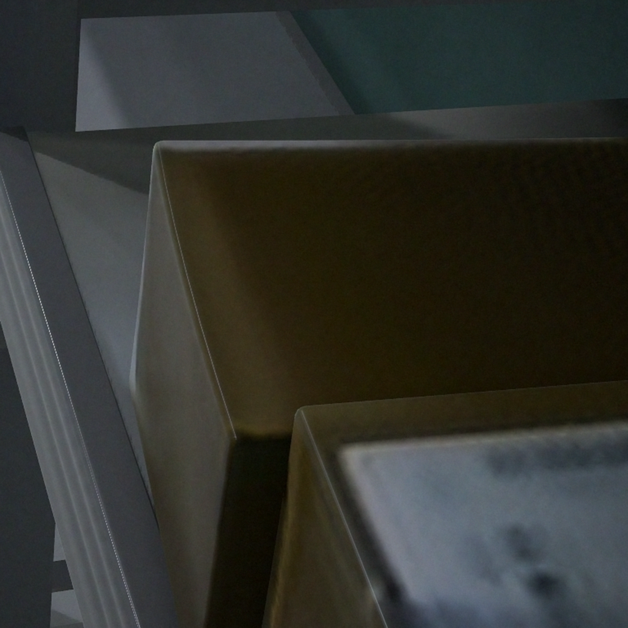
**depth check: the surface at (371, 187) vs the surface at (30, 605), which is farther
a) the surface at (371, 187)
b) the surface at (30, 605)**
b

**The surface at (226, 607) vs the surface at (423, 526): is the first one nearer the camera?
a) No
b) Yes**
a

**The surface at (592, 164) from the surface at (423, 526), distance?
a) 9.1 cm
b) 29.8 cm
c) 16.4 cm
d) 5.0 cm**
c

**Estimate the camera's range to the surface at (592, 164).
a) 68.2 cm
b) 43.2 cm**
b

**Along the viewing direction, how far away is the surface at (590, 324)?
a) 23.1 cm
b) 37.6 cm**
b

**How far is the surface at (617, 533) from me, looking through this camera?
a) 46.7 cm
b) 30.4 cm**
b

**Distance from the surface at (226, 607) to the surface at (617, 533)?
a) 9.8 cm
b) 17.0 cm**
a

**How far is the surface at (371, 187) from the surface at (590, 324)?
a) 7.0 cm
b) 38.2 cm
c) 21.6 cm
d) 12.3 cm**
a

